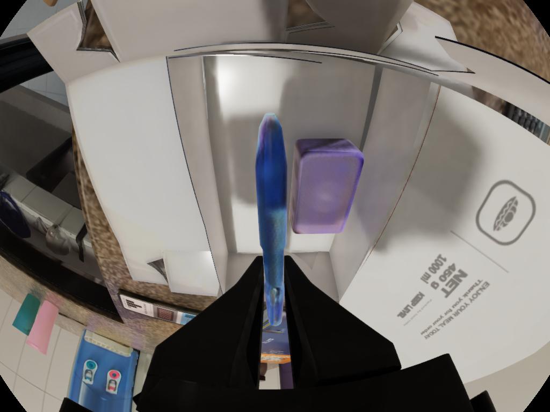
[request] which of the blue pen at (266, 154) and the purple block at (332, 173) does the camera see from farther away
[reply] the purple block
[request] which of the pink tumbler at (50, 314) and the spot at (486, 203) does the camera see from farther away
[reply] the pink tumbler at (50, 314)
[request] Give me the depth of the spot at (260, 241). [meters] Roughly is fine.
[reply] 0.09m
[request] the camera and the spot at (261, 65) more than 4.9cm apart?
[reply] yes
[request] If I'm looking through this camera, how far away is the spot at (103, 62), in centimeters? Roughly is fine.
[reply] 9cm
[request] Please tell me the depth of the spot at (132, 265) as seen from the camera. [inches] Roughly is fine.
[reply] 9in
